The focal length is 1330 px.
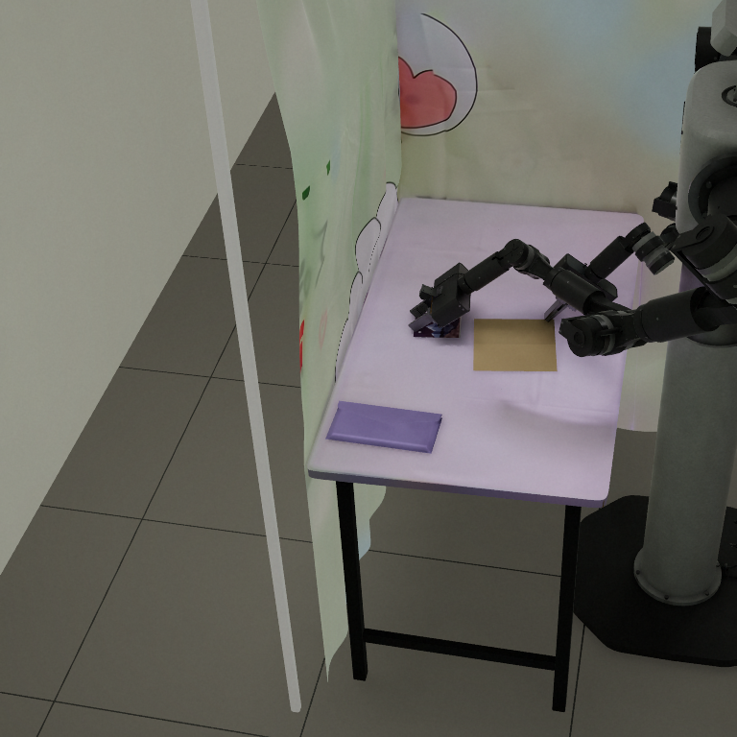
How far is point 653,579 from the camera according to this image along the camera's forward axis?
3.250 m

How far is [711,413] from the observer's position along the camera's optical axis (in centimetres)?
285.6

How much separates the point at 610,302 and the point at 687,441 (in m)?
0.435

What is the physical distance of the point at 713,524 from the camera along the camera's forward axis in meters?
3.096

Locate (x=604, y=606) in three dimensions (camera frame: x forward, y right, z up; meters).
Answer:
(3.249, 0.574, -0.579)

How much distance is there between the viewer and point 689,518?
306.7cm

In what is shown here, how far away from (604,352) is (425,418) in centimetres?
39.8

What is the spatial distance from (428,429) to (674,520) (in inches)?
28.90

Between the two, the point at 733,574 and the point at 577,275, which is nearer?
the point at 577,275

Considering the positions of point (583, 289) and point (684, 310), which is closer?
point (684, 310)

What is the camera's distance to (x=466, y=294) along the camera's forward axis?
2.903 meters

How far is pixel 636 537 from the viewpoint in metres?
3.413

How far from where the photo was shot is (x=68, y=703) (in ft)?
10.321

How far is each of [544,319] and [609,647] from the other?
823 millimetres

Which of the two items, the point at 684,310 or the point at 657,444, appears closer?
the point at 684,310

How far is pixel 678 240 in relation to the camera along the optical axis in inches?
89.04

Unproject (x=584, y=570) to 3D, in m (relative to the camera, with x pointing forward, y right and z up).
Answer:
(3.339, 0.542, -0.506)
